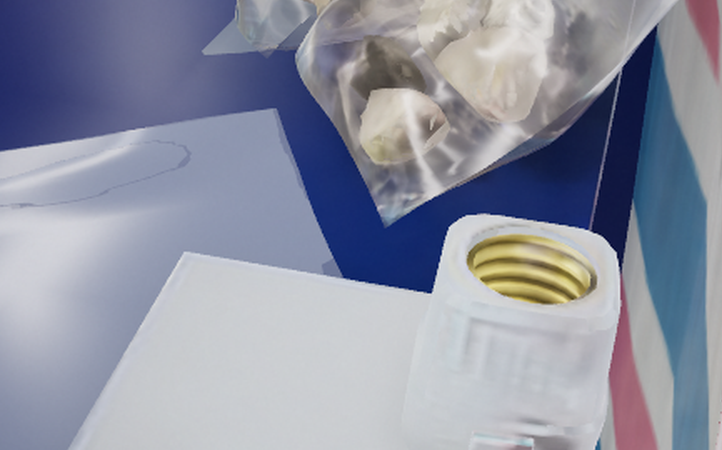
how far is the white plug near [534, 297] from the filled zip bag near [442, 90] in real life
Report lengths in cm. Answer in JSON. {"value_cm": 8.9}
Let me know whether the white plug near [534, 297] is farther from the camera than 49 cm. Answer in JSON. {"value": false}
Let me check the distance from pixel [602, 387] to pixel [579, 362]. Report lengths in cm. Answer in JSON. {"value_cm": 1.2}
